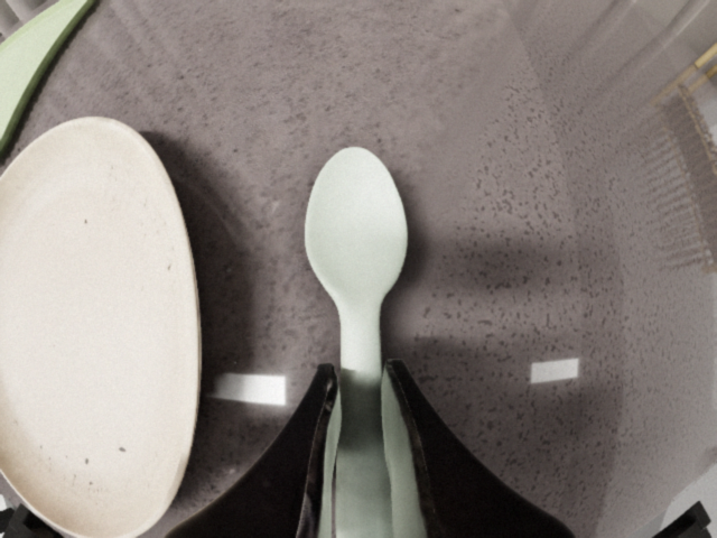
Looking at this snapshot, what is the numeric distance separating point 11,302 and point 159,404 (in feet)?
0.414

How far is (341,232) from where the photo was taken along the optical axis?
10.3cm

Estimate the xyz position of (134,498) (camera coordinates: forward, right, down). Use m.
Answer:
(0.079, -0.092, 0.094)

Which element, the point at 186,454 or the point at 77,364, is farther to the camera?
the point at 77,364

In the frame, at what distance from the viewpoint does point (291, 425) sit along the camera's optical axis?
61 millimetres

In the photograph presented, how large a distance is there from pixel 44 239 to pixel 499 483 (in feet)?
0.686

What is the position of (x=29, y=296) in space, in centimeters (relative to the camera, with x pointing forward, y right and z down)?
(9.9, -17.6, 1.5)

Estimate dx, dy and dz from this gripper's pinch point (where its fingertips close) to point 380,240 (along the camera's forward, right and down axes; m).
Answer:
(0.010, 0.006, -0.044)

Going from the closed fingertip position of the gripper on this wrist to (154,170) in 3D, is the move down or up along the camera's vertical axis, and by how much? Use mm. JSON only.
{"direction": "up", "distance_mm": 71}

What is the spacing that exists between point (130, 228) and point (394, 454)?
0.432ft

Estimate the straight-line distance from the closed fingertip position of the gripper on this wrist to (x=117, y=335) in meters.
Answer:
0.103

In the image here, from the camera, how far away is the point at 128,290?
10.4 cm

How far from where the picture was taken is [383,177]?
0.101 meters

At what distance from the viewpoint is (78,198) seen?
0.362ft

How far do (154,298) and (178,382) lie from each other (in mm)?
35

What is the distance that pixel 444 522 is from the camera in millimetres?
32

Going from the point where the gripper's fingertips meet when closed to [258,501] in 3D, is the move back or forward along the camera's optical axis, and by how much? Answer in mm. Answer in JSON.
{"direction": "back", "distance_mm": 55}

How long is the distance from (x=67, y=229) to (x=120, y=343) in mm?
70

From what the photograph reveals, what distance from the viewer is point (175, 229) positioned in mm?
97

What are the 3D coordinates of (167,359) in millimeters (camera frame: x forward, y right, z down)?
(100, -73, 34)

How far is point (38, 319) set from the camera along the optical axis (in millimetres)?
98

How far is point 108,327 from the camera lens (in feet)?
0.331

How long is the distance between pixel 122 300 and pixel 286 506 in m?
0.112

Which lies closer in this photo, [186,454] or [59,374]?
[186,454]
